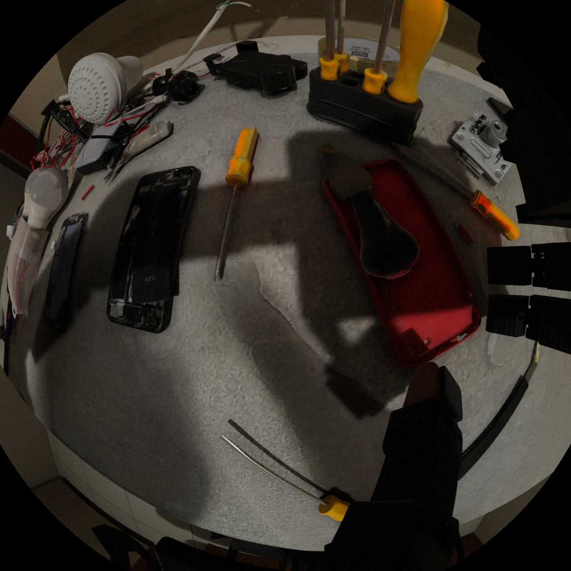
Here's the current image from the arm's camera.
<question>Depth of the black rounded gadget located at column 182, row 93 from the viewer? Round it.</question>
<answer>roughly 17 centimeters</answer>
<question>Tell me the distance from the camera to the black phone clamp located at column 248, row 76. Round it.</question>
<answer>roughly 17 centimeters</answer>
<question>Find the depth of the spot at pixel column 235, row 237. Round it.</question>
<answer>roughly 15 centimeters</answer>
<question>How far off is the spot at pixel column 73, row 395 from whoever took this picture? Round it.</question>
<answer>roughly 14 centimeters</answer>
